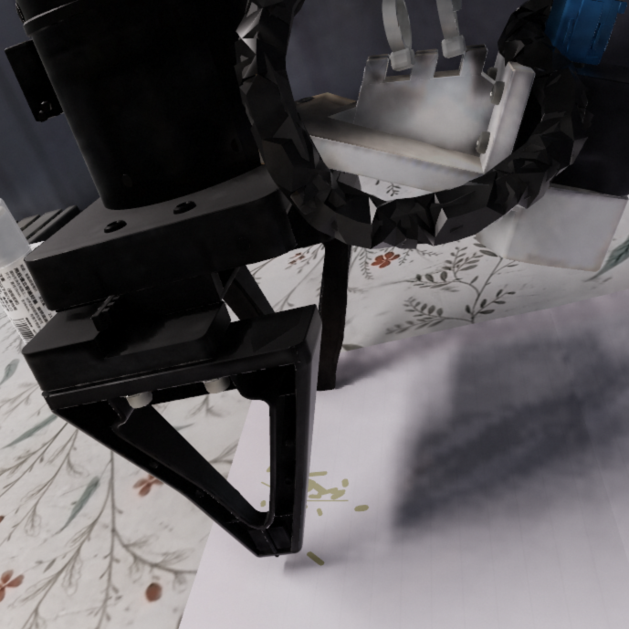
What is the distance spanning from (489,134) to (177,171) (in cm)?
7.5

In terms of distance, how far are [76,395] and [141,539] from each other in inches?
3.87

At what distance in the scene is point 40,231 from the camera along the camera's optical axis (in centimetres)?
67.4

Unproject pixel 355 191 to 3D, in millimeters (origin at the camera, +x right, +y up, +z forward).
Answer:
(8, 25, 154)

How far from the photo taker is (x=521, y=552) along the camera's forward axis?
18.8 centimetres

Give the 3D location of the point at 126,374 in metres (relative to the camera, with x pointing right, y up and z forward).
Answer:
(-0.042, -0.013, 0.161)

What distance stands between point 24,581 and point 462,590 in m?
0.153

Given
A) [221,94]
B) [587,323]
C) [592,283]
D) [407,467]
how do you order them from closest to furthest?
1. [221,94]
2. [407,467]
3. [587,323]
4. [592,283]

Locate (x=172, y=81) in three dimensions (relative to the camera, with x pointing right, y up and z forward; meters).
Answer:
(-0.032, 0.053, 0.170)

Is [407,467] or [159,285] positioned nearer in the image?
[159,285]

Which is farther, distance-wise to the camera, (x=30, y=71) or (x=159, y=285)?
(x=30, y=71)

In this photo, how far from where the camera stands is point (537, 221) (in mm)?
183

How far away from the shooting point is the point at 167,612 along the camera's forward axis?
0.211 metres

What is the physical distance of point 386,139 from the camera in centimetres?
18.6

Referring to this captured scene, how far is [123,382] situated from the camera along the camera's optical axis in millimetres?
162

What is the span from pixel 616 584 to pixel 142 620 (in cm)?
13.2

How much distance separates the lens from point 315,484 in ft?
0.777

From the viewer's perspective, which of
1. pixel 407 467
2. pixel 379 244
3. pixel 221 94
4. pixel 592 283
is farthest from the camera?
pixel 592 283

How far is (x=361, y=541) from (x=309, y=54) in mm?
451

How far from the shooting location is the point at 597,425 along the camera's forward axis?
22.0 cm

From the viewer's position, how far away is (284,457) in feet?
0.622

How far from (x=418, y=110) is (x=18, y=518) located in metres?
0.213

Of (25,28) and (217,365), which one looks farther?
(25,28)
